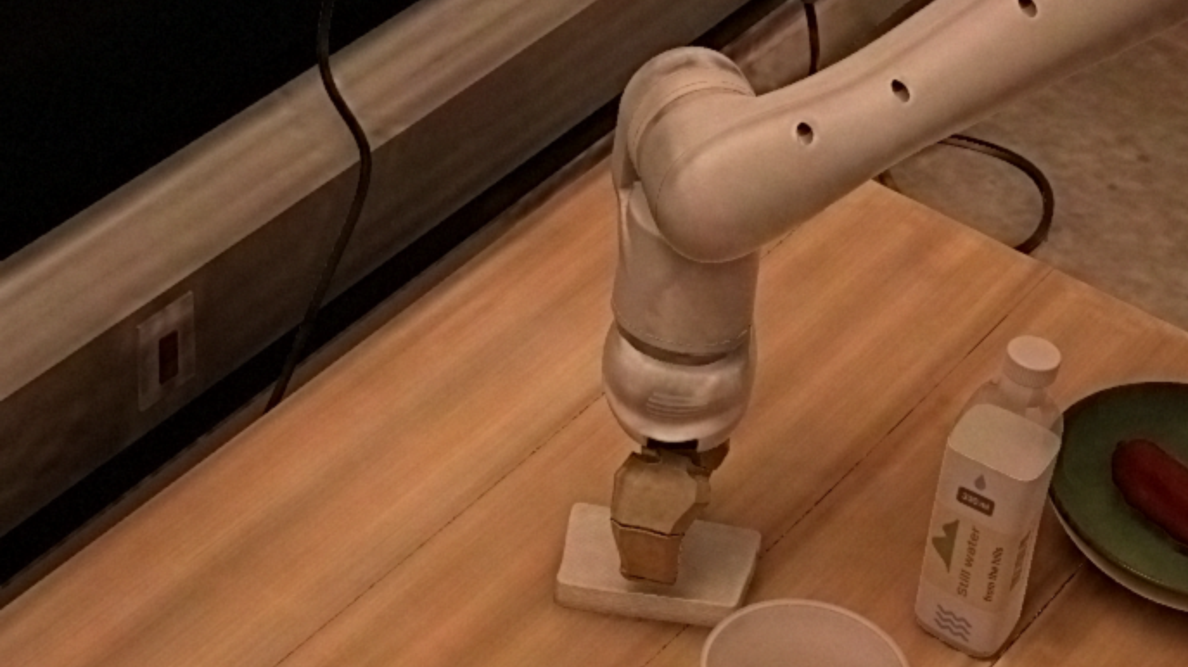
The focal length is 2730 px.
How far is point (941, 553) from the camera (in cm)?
158.8
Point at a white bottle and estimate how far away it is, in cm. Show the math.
Location: (986, 503)
Edges: (935, 501), (1039, 526)
Apparent span = sqrt((1039 - 935)^2 + (526 - 501)^2) = 107 px
Physical span ≈ 6.4 cm
Distance from the camera = focal length * physical span / apparent span = 2730 * 6.4 / 107 = 163.3 cm
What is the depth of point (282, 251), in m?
1.968
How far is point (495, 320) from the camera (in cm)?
181.9
